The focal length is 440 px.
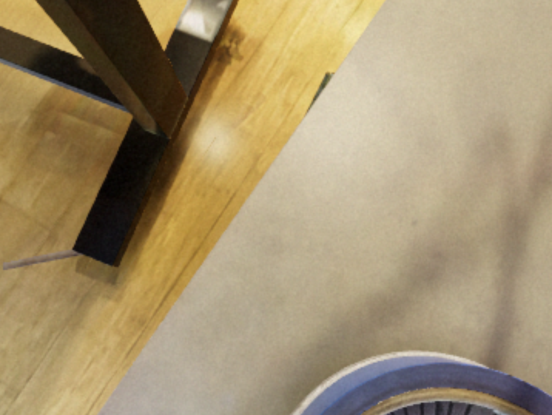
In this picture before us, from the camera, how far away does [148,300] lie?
2.929 ft

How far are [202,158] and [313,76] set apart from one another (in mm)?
302

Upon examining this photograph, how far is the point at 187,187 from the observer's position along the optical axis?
95.3 cm

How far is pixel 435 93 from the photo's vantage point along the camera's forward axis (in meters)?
0.163

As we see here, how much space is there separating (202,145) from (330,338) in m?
0.868

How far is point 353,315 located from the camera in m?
0.143

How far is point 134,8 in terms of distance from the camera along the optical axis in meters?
0.624

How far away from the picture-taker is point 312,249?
0.491 feet

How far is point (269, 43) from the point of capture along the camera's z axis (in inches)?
40.64

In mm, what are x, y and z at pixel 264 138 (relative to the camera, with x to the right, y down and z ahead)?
(-22, -138, 976)

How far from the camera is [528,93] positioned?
162 millimetres

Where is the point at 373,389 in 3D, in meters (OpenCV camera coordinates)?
(0.025, 0.047, 0.106)

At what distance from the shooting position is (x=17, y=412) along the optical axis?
2.765 feet

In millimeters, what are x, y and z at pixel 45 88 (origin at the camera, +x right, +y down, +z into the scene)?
(-496, -244, 1021)
